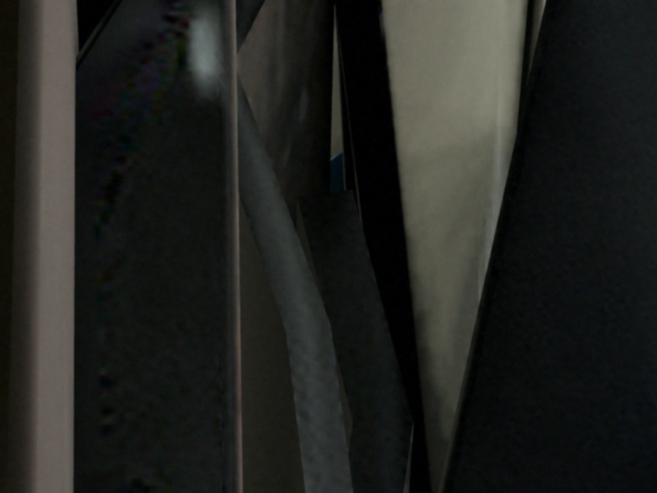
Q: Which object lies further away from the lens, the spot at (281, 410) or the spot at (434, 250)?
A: the spot at (434, 250)
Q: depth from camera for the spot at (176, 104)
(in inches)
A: 18 inches
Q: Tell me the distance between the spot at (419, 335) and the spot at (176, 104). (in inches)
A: 7 inches
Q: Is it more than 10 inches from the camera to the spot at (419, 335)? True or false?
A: true
